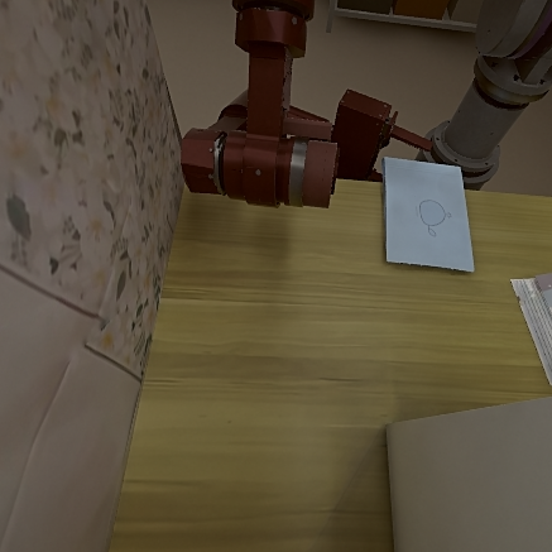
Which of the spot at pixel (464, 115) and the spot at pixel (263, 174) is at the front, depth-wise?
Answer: The spot at pixel (263, 174)
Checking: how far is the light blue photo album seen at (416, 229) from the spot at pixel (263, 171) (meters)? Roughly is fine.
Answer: 0.32 m
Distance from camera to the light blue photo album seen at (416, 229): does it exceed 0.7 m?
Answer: No
